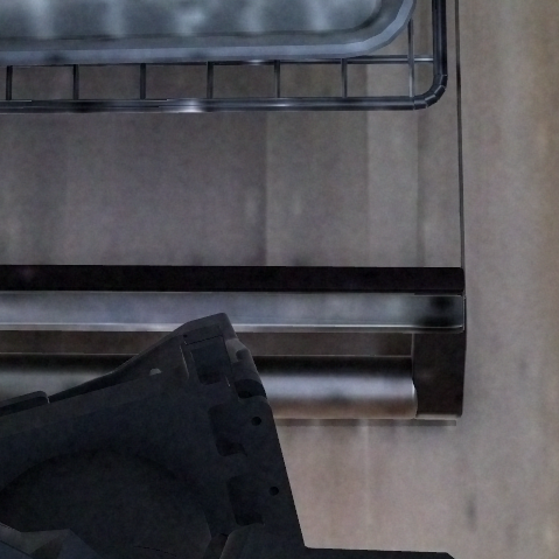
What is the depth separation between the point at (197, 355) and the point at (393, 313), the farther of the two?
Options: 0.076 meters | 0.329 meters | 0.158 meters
0.158 meters
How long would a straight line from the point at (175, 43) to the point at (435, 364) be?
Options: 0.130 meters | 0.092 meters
0.130 meters
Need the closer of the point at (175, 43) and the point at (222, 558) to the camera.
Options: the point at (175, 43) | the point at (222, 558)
the point at (222, 558)
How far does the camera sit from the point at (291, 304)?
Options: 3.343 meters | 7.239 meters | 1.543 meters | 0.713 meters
0.713 meters
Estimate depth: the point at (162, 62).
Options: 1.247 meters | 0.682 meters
0.682 meters
